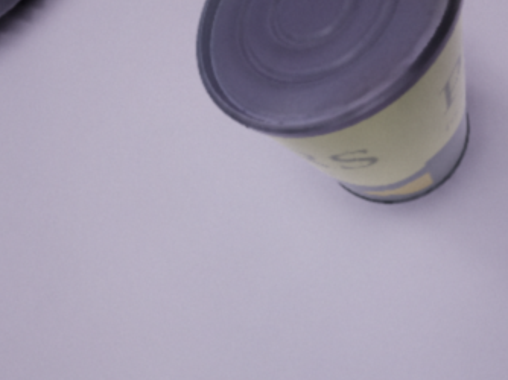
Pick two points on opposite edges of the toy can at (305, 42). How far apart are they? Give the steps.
Actual size ≈ 4.3 cm
Opposite edges: (196, 45), (463, 40)
Size in the image = √((463 - 196)² + (45 - 40)²) = 267 px
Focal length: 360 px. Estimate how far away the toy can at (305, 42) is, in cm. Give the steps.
Depth = focal length · actual size / size in the image = 360 · 4.3 / 267 = 5.8 cm
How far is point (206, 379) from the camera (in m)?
0.112
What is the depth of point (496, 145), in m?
0.095
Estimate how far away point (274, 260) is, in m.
0.113
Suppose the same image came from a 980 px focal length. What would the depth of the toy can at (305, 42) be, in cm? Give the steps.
Depth = focal length · actual size / size in the image = 980 · 4.3 / 267 = 15.8 cm
